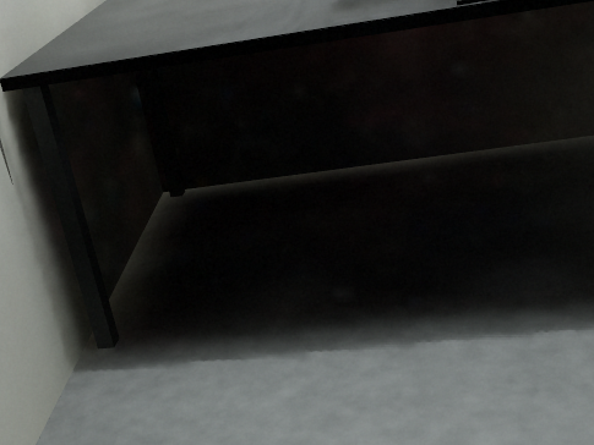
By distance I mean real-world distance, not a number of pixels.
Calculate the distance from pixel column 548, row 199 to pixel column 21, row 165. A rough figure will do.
1.5 m
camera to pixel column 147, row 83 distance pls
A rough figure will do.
3.0 m
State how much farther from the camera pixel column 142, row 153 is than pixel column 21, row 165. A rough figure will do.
1.0 m
